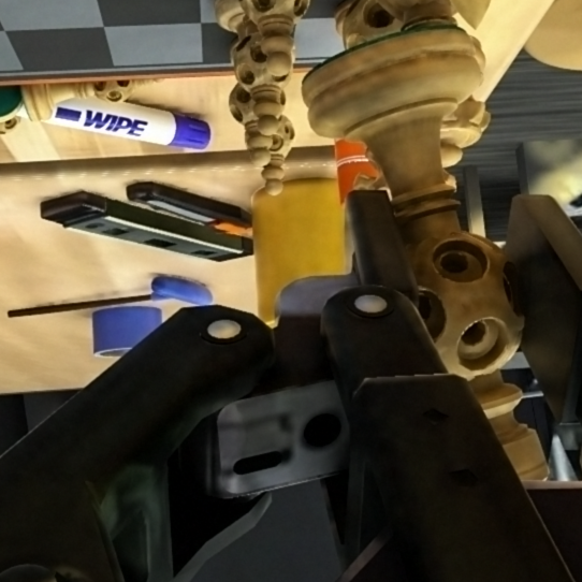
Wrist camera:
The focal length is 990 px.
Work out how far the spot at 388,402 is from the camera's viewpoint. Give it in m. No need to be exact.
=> 0.10
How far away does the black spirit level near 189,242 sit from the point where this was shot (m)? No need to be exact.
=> 0.81
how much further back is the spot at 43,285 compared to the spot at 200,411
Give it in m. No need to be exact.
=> 0.90
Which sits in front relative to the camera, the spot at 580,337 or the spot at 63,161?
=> spot at 580,337
